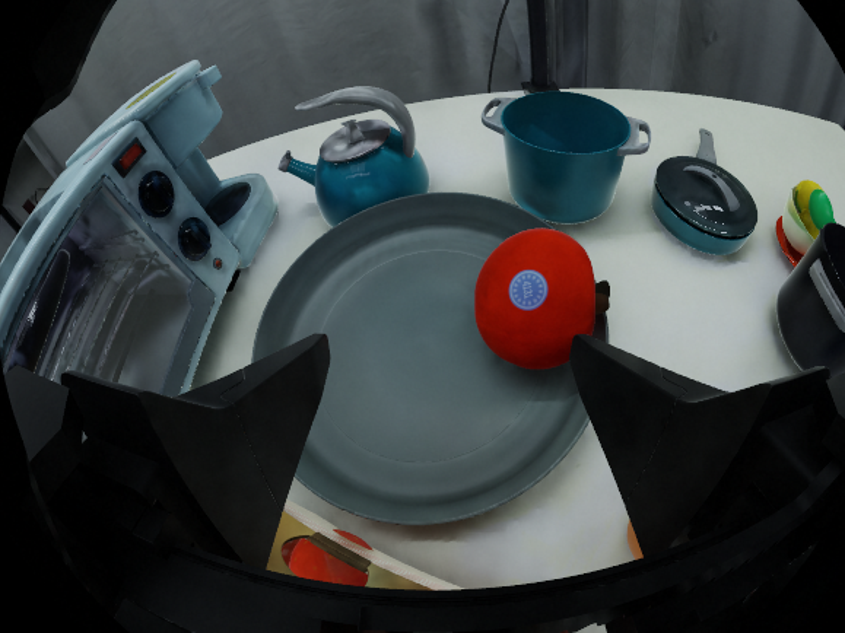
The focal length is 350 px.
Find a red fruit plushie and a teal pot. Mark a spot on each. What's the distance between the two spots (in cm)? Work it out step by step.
Red fruit plushie: pixel (536, 273), depth ~ 17.6 cm
Teal pot: pixel (585, 145), depth ~ 32.5 cm
Offset in the image plane ~ 16.9 cm
Depth offset = 32.5 - 17.6 = 14.9 cm
Total distance = sqrt(offset in the image plane**2 + depth offset**2) = sqrt(16.9**2 + 14.9**2) = 22.5 cm
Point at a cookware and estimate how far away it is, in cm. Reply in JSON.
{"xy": [695, 197], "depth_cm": 25.0}
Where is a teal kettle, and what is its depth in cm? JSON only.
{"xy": [336, 196], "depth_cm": 29.8}
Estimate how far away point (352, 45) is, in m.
0.762
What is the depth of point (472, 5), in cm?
69.1
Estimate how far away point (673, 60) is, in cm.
73.0
